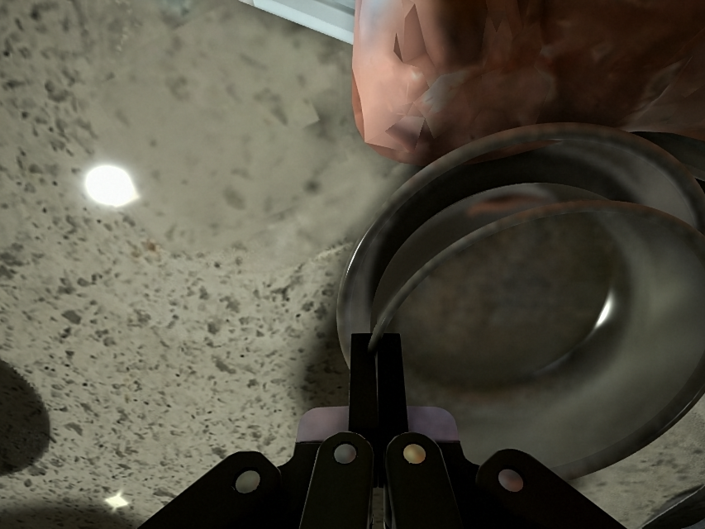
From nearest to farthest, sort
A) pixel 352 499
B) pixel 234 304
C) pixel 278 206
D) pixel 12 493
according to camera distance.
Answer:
pixel 352 499 < pixel 278 206 < pixel 234 304 < pixel 12 493

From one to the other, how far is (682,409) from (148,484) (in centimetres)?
25.6

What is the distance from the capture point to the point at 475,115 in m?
0.114

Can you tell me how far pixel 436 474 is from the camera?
0.076m

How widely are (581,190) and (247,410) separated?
17.5 cm

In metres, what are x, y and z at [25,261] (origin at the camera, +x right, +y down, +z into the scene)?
(-0.127, -0.001, 0.158)

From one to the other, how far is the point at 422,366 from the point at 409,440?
3.44 inches

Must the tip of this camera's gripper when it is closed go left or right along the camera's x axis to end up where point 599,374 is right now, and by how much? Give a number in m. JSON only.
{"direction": "right", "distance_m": 0.094}

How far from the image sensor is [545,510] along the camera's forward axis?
0.068 m

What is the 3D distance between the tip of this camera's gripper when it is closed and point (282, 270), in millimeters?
57

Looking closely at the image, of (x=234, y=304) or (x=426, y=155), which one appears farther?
(x=234, y=304)

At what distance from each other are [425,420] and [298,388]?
10.9cm

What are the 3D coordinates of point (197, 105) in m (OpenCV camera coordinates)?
(-0.051, -0.052, 0.131)

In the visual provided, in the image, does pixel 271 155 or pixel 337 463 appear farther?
pixel 271 155

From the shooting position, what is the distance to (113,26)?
0.396ft

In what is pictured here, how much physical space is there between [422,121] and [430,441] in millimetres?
87

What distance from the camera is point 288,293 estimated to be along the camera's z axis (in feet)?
0.541

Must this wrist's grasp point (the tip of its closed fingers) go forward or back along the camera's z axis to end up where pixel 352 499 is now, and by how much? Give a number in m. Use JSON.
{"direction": "back", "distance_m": 0.054}

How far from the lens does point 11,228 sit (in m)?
0.152

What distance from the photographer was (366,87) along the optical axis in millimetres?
115

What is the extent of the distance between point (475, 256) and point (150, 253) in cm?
12.5

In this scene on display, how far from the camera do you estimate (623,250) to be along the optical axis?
0.139 m

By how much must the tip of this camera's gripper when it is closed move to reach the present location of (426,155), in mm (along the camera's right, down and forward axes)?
(16, -65, -1)

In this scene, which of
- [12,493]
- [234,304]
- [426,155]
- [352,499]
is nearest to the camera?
[352,499]

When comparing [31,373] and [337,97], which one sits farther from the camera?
[31,373]

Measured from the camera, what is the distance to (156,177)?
142 millimetres

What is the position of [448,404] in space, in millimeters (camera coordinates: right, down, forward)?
(42, 61, 168)
